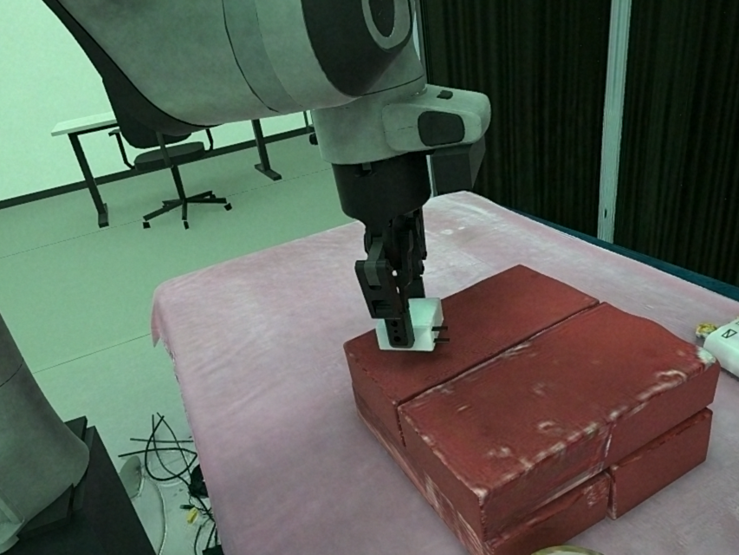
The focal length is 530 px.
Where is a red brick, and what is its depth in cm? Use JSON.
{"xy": [597, 365], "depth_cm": 44.2}
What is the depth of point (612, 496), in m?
0.426
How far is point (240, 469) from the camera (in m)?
0.555
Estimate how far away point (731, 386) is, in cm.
54.9
